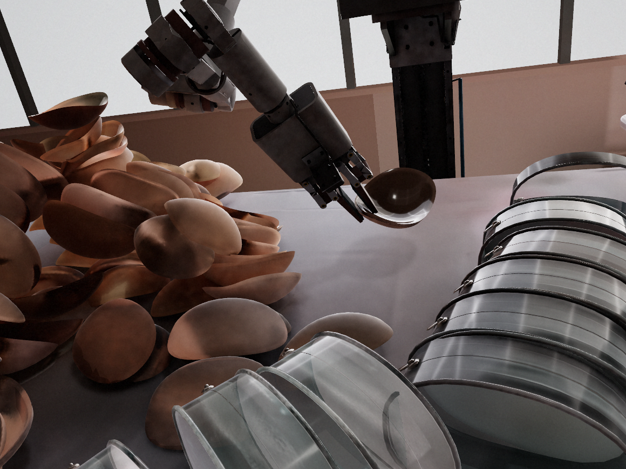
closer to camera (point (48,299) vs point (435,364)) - Point (435,364).
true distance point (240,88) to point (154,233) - 0.23 m.
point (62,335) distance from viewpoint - 0.59 m.
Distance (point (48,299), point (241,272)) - 0.24 m.
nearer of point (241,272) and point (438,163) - Point (241,272).
